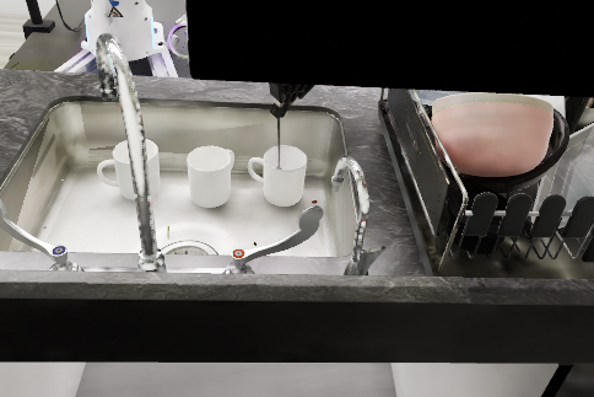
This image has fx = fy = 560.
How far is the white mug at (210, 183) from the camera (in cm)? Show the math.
Physical size ≈ 11.2 cm
Edge pixels: (210, 146), (210, 207)
Size in pixels = 207 - 146 = 61 px
Distance from the camera = focal length × physical size / size in pixels = 560 × 11.2 / 61 = 102.8 cm
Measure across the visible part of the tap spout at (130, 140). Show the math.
Physical size ≈ 22.7 cm
Edge pixels: (102, 33), (157, 238)
Size in pixels = √((157 - 102)² + (238 - 33)²) = 212 px
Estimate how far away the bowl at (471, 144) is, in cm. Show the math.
Physical size ≈ 12.9 cm
Edge pixels: (440, 139), (549, 139)
Size in pixels = 549 - 440 = 109 px
Distance from the camera = focal length × physical size / size in pixels = 560 × 12.9 / 109 = 66.3 cm
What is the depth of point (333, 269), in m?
0.728
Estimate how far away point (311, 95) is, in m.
1.095
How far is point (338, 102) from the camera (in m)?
1.081
